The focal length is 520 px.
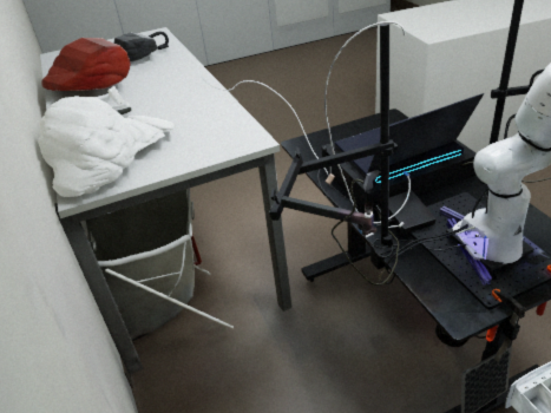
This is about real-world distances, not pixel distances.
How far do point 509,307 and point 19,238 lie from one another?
1.213m

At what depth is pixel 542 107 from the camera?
3.814 ft

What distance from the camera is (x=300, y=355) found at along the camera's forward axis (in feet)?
7.485

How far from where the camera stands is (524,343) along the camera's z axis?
2201 mm

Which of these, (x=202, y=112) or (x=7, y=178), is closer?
(x=7, y=178)

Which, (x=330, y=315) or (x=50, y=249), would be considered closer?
(x=50, y=249)

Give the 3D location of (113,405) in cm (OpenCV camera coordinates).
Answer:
(-44.2, 54.5, 145.1)

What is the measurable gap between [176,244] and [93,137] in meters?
0.544

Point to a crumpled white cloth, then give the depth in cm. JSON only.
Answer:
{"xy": [86, 141], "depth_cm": 171.1}

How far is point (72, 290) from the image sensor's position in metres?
1.472

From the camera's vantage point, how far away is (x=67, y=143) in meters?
1.723

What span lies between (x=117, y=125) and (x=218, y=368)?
113.0 cm

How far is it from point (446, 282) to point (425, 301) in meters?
0.103

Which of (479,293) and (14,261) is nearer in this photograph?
(14,261)

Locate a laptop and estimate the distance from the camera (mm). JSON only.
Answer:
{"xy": [430, 133], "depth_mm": 1740}

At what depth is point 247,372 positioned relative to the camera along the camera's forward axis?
2244 millimetres

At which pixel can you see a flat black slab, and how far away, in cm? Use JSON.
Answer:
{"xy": [422, 217], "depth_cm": 169.8}

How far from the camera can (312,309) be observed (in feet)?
8.145

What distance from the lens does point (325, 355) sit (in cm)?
226.7

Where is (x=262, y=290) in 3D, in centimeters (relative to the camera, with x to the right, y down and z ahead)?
(-6.4, 42.5, 261.5)
